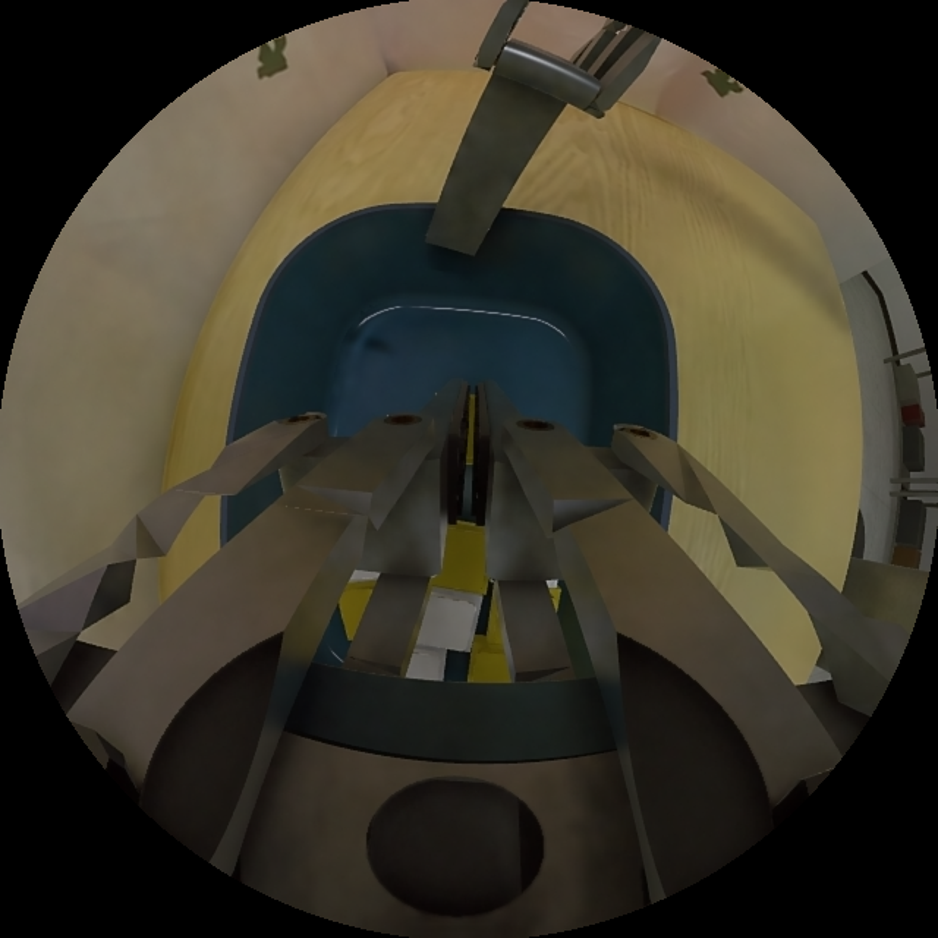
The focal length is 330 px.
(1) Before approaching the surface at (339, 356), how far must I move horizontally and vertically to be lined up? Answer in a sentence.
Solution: To point right at the surface at (339, 356), I need to shift 2.7 inches to the left and 0.8 inches up.
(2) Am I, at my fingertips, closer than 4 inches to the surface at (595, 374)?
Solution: yes
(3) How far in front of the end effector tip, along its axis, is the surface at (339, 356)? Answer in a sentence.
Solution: Along the tool axis, the surface at (339, 356) sits beyond the tool tip by 1.3 inches.
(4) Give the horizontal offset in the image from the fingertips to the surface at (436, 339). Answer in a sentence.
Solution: The left/right gap between the gripper fingers and the surface at (436, 339) measures 0.7 inches to the left.
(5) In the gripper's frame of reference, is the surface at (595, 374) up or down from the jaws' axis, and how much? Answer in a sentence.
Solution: In gripper coordinates, the vertical correction needed to align with the surface at (595, 374) is 0.5 inches up.
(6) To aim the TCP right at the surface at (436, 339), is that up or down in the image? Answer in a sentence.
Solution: Per the wrist feed, pointing the jaws at the surface at (436, 339) needs a move up.
